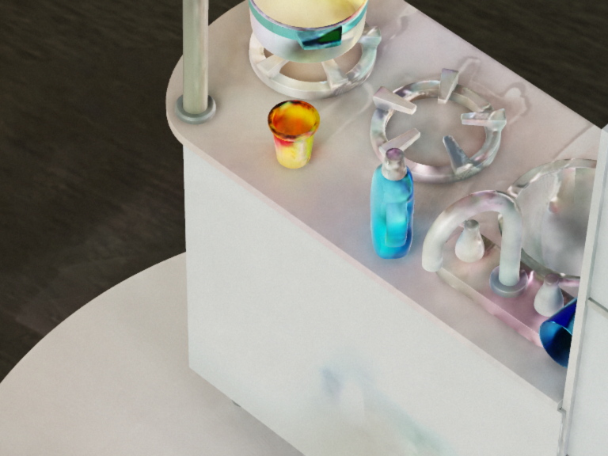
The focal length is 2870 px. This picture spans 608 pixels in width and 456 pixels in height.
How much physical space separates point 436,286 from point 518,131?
0.23 metres

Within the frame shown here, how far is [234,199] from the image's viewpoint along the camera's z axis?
114.63 inches

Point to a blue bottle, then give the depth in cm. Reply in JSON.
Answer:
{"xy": [395, 219], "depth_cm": 274.3}

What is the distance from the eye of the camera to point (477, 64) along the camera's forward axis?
2983mm

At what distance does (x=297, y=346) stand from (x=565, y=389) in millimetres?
400

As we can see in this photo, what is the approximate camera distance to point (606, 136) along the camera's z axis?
2.42 meters

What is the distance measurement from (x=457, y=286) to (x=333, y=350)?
21.5 centimetres

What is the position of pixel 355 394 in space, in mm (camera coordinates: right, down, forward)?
(54, 173, 2968)

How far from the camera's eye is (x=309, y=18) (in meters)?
2.98

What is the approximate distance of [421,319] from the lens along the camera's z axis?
278.8 cm

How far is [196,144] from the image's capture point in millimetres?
2906

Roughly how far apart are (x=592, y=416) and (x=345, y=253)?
302 millimetres

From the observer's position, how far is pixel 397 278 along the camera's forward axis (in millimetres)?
2795

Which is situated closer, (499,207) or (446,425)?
(499,207)

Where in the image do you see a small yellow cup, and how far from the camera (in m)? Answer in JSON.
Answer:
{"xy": [291, 138], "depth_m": 2.837}

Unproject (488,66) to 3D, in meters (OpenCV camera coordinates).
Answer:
(0.191, -0.168, 2.981)

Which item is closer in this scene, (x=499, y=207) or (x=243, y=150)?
(x=499, y=207)

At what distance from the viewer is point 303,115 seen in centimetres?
287.6

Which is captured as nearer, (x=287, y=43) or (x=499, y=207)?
(x=499, y=207)
